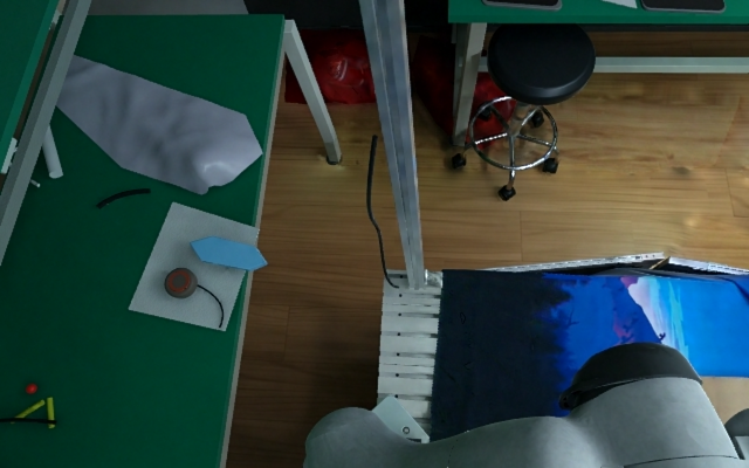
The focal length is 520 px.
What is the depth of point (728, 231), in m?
1.823
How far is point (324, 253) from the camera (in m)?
1.899
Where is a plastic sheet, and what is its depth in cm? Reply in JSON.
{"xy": [200, 132], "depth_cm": 117.8}
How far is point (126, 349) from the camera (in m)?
1.054
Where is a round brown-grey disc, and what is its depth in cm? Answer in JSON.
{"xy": [186, 283], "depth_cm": 106.0}
